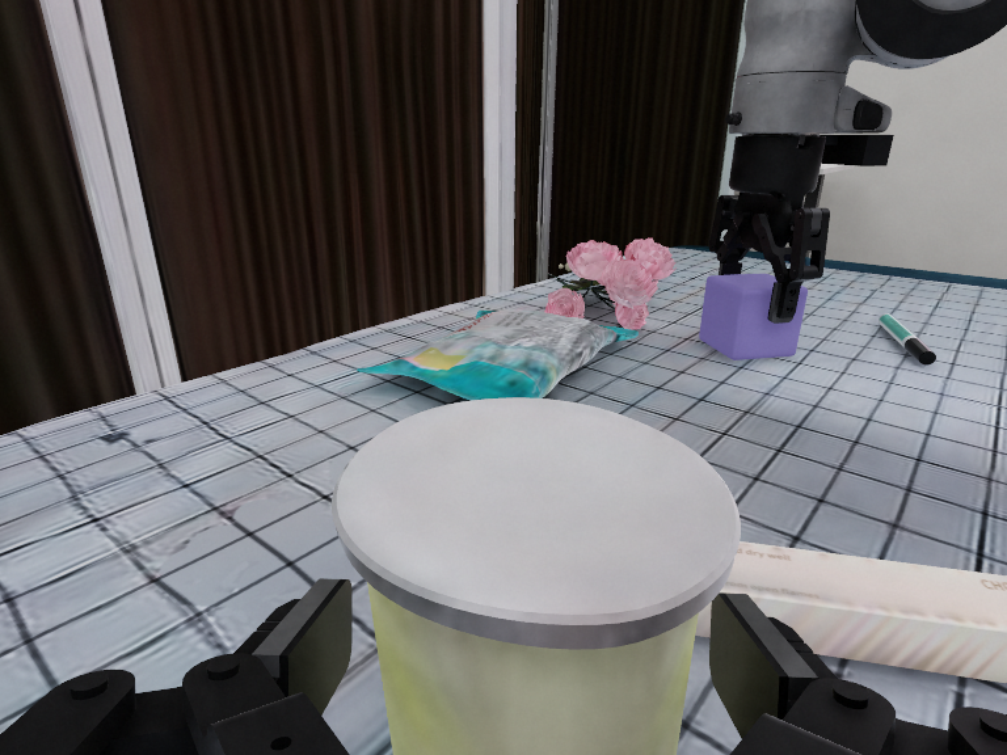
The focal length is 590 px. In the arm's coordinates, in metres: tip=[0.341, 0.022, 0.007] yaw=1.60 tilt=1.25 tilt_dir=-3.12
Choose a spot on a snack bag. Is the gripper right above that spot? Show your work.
Snack bag: at (535, 348)
Going straight down, the gripper lands at: (527, 686)
Error right in the image ≈ 0.004 m
Error up in the image ≈ 0.349 m
Image right, in the arm's axes = (cos(yaw), sin(yaw)) = (cos(1.60), sin(1.60)) = (-0.029, 1.000)
Image up, in the arm's axes = (-sin(yaw), cos(yaw)) = (-1.000, -0.029)
Move = error right × image right + error up × image up = 0.004 × (-0.029, 1.000) + 0.349 × (-1.000, -0.029) = (-0.349, -0.006) m
New position = tip + move = (0.341, 0.022) + (-0.349, -0.006) = (-0.008, 0.016) m
Length of the move = √((-0.349)² + (-0.006)²) = 0.349 m
Lined up (within 0.02 m)? 0.349 ≥ 0.02, so no
